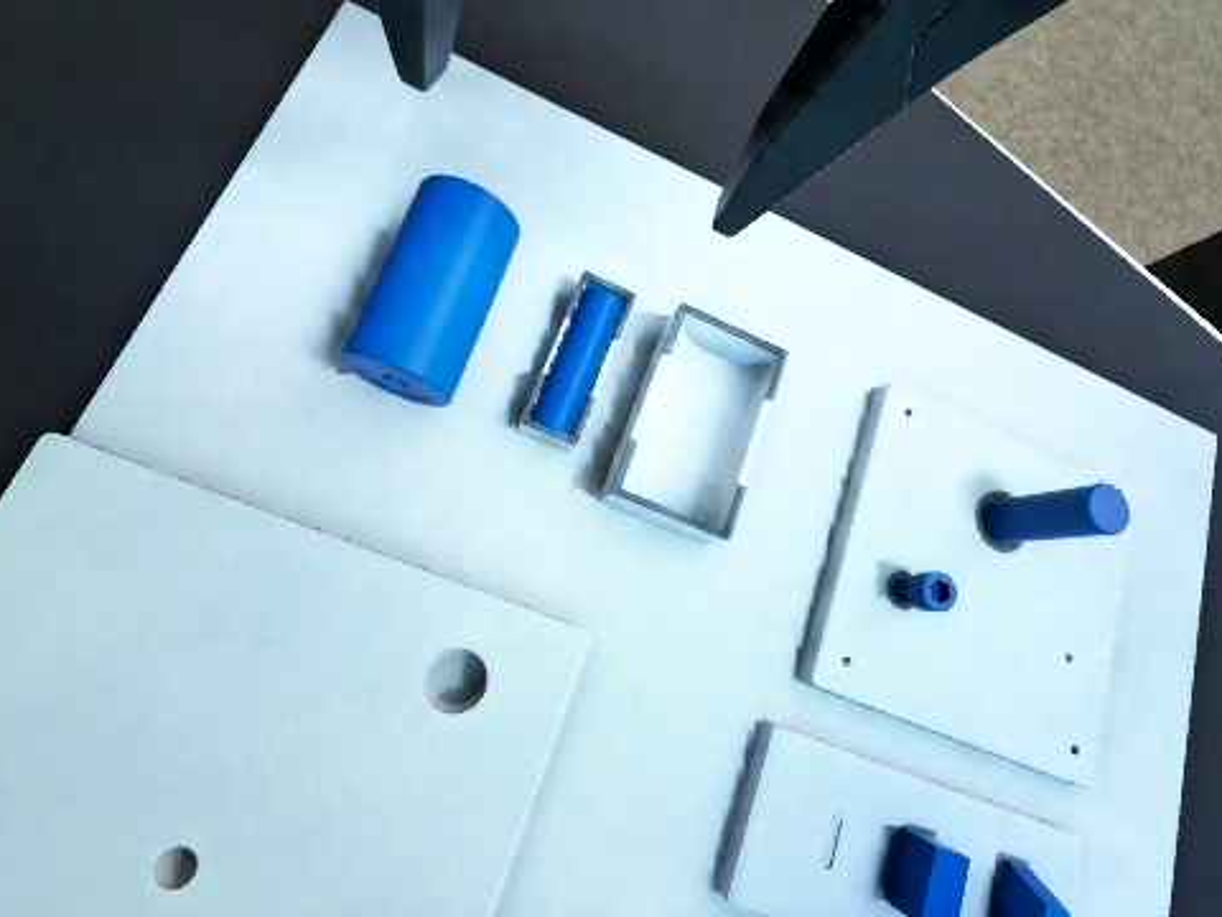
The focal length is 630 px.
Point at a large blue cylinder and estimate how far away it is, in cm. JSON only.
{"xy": [403, 312], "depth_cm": 16.5}
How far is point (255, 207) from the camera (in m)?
0.194
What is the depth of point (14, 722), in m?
0.145
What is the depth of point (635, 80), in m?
0.244
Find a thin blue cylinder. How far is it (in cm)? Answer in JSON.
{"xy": [574, 380], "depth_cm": 19.2}
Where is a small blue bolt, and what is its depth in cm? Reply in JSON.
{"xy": [935, 597], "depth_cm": 19.8}
